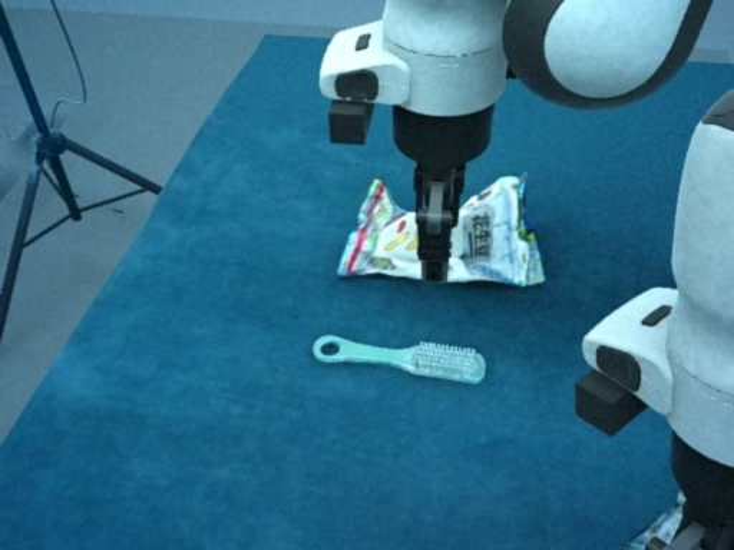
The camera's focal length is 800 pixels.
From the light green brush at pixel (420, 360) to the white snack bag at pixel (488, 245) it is 0.14 metres.
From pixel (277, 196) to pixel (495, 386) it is 0.36 metres.
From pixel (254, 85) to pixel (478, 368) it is 0.58 metres.
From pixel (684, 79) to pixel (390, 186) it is 0.46 metres.
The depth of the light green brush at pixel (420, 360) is 0.73 metres.
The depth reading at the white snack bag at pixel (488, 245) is 0.79 metres.
